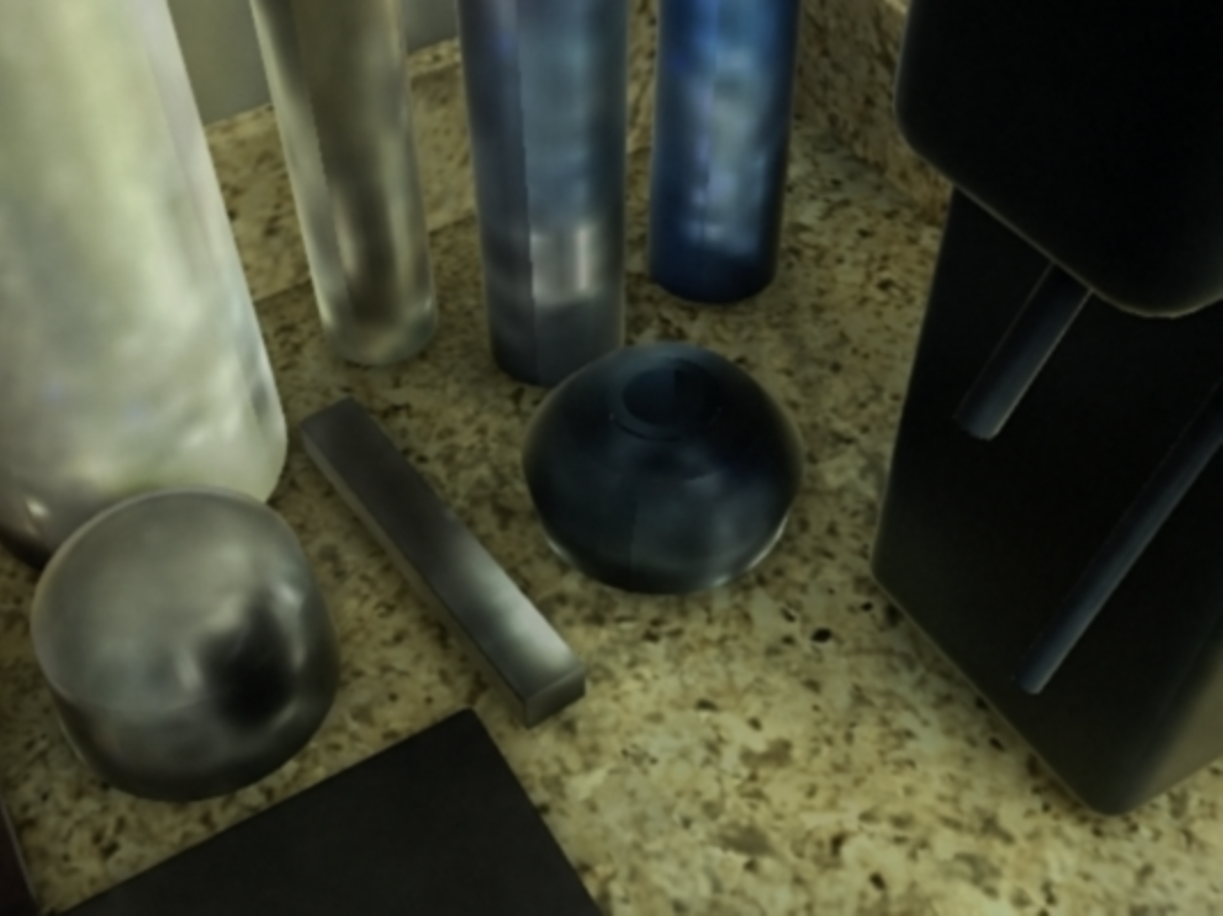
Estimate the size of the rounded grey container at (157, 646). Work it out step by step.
Actual size: about 12.4 cm
Opposite edges: (121, 502), (249, 786)
Size in the image = sqrt((249 - 121)^2 + (786 - 502)^2) = 312 px
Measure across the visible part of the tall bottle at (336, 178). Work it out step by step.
Actual size: about 6.0 cm
Opposite edges: (291, 184), (419, 168)
Size in the image = sqrt((419 - 291)^2 + (184 - 168)^2) = 129 px
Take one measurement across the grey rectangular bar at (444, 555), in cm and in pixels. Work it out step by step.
Actual size: about 3.4 cm
Opposite edges: (410, 583), (472, 534)
Size in the image = sqrt((472 - 410)^2 + (583 - 534)^2) = 79 px
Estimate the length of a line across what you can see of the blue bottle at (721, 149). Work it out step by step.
Actual size: about 6.6 cm
Opposite edges: (651, 146), (789, 152)
Size in the image = sqrt((789 - 651)^2 + (152 - 146)^2) = 138 px
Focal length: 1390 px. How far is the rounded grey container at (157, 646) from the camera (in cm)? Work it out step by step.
Depth = focal length * actual size / size in the image = 1390 * 12.4 / 312 = 55.2 cm
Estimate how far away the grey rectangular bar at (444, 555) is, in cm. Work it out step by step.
Depth = focal length * actual size / size in the image = 1390 * 3.4 / 79 = 59.8 cm
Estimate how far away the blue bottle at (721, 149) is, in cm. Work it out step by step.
Depth = focal length * actual size / size in the image = 1390 * 6.6 / 138 = 66.5 cm
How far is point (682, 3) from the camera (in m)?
0.608
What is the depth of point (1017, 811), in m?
0.526
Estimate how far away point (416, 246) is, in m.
0.670
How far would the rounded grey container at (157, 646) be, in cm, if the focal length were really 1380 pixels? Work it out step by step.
Depth = focal length * actual size / size in the image = 1380 * 12.4 / 312 = 54.8 cm
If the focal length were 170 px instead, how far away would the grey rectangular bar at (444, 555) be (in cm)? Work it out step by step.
Depth = focal length * actual size / size in the image = 170 * 3.4 / 79 = 7.3 cm
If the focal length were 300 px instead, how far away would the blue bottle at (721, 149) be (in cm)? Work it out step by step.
Depth = focal length * actual size / size in the image = 300 * 6.6 / 138 = 14.3 cm
